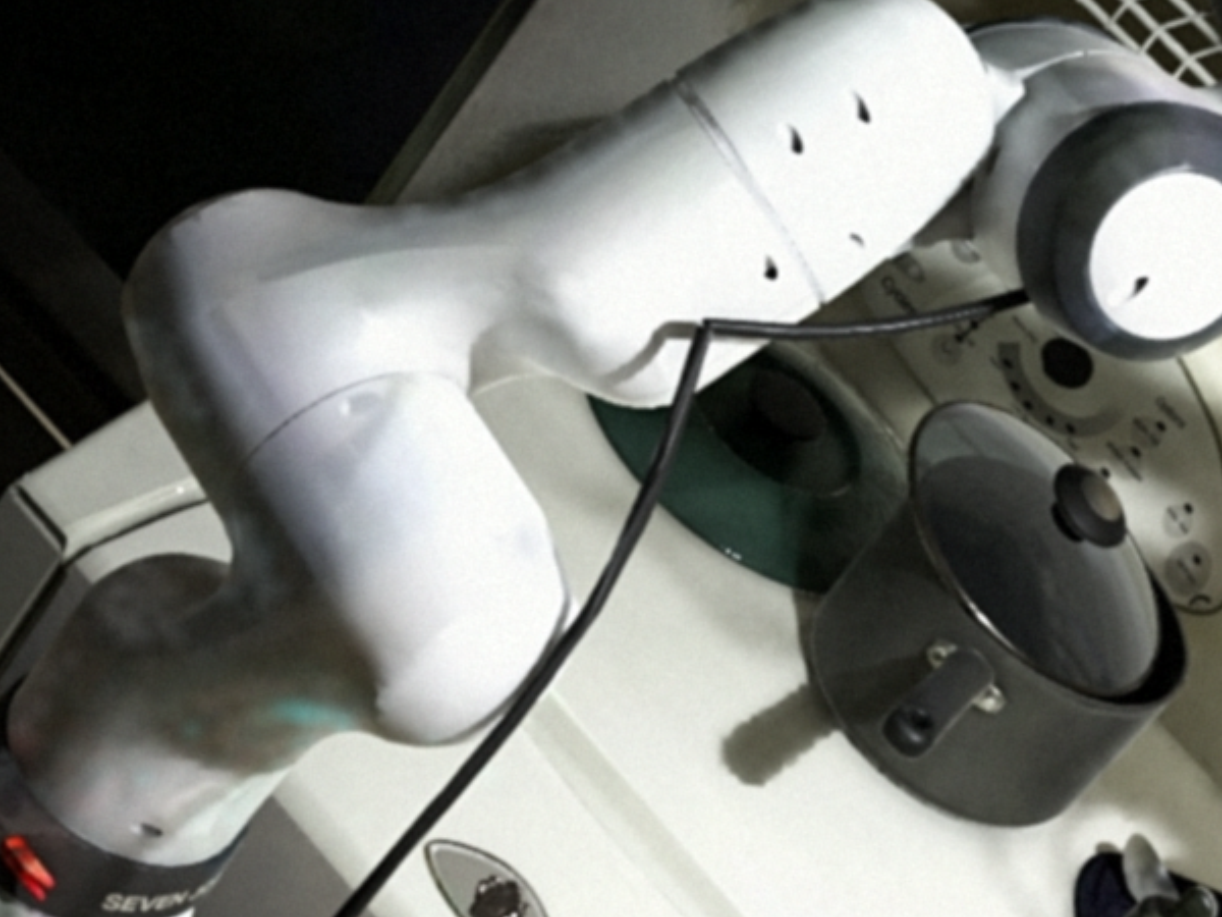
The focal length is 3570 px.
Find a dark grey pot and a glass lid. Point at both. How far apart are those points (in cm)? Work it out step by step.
Dark grey pot: at (919, 640), depth ≈ 193.1 cm
Glass lid: at (1080, 557), depth ≈ 196.7 cm
Difference in the image plane ≈ 9.9 cm
Depth difference = 196.7 - 193.1 = 3.6 cm
Distance = √(difference in the image plane² + depth difference²) = √(9.9² + 3.6²) = 10.5 cm
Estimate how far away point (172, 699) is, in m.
1.439
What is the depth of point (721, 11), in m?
2.607
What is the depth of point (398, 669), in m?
1.360
